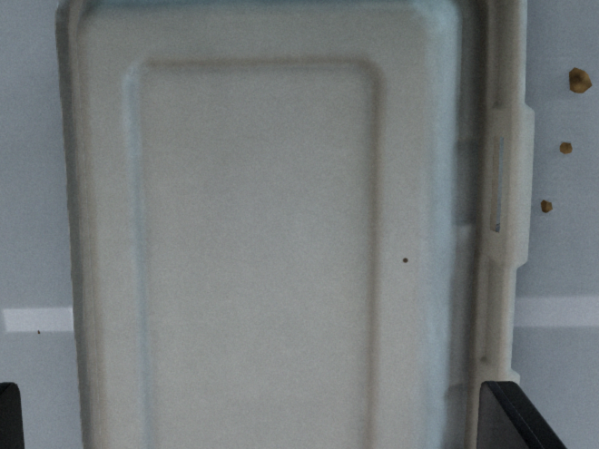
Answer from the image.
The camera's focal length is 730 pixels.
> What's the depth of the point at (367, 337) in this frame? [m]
0.226 metres.
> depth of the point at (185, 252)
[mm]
229 millimetres.
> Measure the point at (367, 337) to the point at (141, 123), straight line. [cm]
9.6 centimetres.
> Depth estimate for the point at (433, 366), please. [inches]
9.0 inches.
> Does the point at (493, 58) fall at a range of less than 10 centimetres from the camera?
No.
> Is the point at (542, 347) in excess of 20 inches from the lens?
No.
